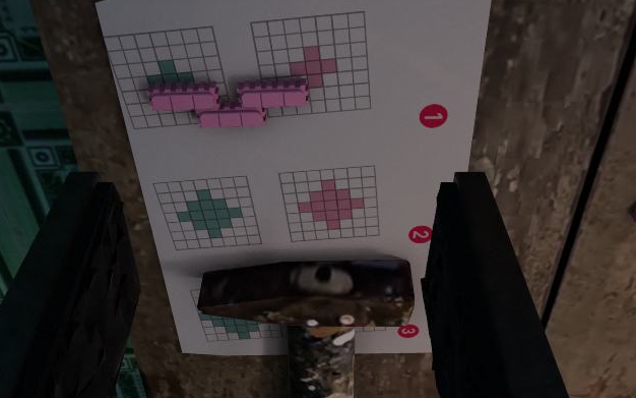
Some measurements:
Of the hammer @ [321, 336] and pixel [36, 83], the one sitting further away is pixel [36, 83].
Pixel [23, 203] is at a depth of 0.644 m.
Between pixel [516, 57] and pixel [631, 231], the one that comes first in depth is pixel [516, 57].
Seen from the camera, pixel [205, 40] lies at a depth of 0.207 m.
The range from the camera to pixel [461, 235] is 0.083 m.
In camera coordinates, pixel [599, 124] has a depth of 0.229 m.
